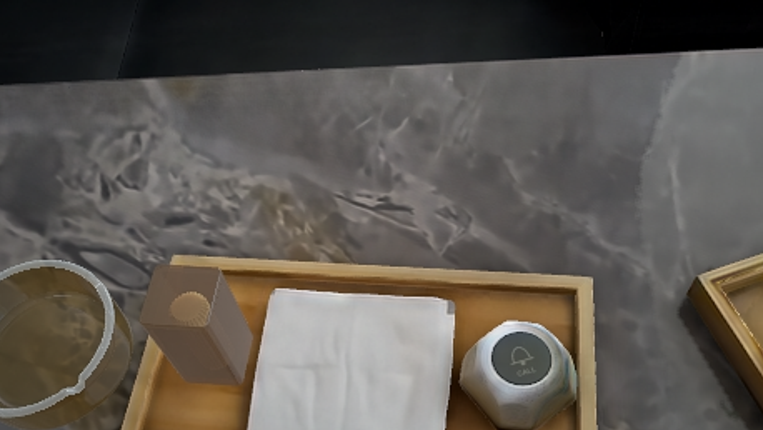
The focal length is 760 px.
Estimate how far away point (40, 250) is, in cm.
55.5
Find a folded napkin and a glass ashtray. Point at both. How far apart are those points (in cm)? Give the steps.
Folded napkin: at (335, 392), depth: about 44.9 cm
Glass ashtray: at (37, 365), depth: about 48.9 cm
Gap in the image plane: about 19.5 cm
Depth gap = 48.9 - 44.9 = 4.0 cm
Straight-line distance = sqrt(gap in the image plane^2 + depth gap^2) = sqrt(19.5^2 + 4.0^2) = 19.9 cm
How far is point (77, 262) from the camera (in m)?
0.547
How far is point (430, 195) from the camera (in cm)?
54.8
